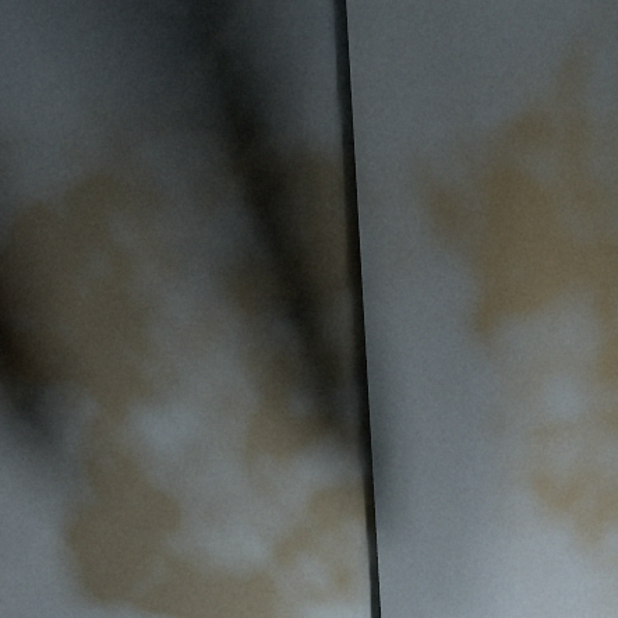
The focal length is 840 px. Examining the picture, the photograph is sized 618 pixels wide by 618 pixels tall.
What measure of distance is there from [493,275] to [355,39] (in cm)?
2.7

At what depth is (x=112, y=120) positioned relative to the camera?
3.32 inches

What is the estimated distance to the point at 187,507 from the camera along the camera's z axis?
0.10 metres

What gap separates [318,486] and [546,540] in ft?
0.09

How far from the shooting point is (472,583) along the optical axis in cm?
9.9

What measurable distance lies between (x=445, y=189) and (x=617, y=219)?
18 millimetres

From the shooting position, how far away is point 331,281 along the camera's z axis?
9.0 cm

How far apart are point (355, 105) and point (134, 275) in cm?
2.9

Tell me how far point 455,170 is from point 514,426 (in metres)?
0.03

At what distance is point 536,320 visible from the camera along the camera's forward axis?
8.9cm

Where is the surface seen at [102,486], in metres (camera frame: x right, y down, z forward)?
(-0.024, 0.021, 0.097)

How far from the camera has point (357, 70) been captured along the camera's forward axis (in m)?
0.08

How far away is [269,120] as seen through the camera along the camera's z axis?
0.278ft

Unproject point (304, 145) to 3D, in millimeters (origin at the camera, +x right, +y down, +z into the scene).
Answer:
(0, -16, 85)

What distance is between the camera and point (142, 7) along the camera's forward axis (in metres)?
0.08

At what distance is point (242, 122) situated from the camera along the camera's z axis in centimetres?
8.5

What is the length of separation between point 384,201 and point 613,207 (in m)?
0.02

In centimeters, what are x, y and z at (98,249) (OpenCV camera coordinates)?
(-2.2, -0.6, 8.8)
